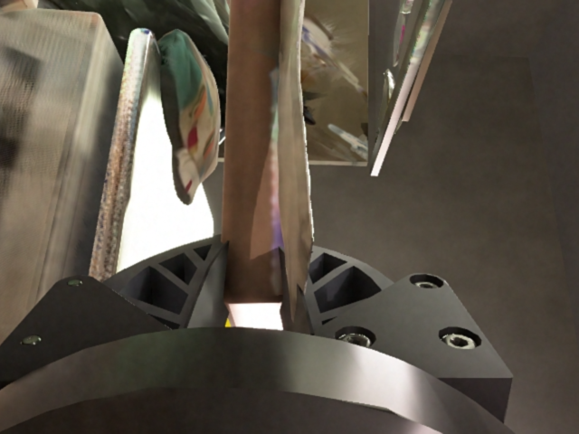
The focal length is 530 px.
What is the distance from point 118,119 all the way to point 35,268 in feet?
0.33

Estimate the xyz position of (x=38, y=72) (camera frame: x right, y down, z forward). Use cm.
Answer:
(-15.3, -8.8, 31.6)

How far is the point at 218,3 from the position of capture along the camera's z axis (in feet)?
1.59

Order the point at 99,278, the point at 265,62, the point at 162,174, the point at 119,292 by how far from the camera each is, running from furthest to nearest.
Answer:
the point at 162,174, the point at 99,278, the point at 265,62, the point at 119,292

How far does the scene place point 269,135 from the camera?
15.2cm

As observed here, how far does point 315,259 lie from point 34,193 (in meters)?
0.22

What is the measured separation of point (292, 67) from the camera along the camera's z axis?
0.384 ft

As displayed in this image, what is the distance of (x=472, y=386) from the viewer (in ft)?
0.23

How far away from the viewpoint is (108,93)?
0.35m

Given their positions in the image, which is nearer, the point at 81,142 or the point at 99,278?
the point at 99,278

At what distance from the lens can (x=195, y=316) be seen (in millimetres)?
100

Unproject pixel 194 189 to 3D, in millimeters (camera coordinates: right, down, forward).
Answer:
(-81, -23, 444)

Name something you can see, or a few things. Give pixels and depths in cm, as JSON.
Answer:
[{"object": "package", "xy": [255, 298], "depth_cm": 13.3}]

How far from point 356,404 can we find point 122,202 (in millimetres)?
276

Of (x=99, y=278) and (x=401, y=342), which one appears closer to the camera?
(x=401, y=342)

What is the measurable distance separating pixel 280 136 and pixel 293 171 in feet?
0.11

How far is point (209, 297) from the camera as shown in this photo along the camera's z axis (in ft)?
0.38

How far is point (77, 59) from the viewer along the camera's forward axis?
0.32 metres
